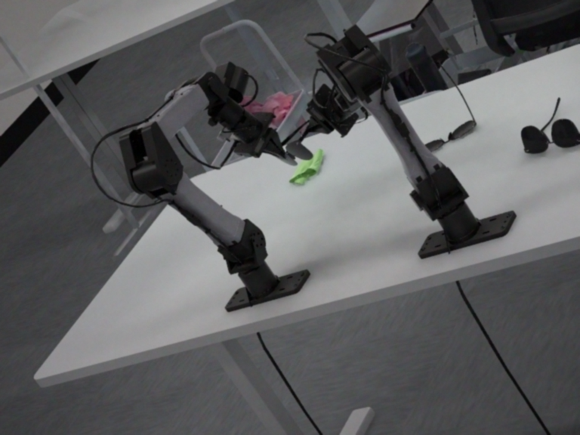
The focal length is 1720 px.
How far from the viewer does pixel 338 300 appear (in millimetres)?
3321

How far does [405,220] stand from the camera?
345.5cm

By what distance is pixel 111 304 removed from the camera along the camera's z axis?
3994 mm

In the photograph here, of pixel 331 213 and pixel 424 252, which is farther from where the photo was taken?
pixel 331 213

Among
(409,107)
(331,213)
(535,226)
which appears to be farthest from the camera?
(409,107)

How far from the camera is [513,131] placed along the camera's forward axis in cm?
352.4

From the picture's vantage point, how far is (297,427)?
424.8cm

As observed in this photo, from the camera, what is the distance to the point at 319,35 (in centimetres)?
314.1

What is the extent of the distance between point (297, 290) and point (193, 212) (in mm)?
262

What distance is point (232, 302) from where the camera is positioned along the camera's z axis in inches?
140.80

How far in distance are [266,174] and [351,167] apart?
0.340 meters

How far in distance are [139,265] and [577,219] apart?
1.379 metres

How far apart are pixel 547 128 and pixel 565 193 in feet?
1.039

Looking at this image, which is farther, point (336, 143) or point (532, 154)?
point (336, 143)

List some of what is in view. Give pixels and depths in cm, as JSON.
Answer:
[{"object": "green cloth", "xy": [306, 171], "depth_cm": 397.1}, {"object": "black sunglasses", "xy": [564, 138], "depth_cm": 330.2}]

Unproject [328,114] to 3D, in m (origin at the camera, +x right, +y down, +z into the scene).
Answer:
(0.077, -0.208, 3.486)

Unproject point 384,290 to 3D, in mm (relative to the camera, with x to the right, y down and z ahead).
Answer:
(179, 138, 3254)

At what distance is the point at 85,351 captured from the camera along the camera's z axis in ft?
12.596
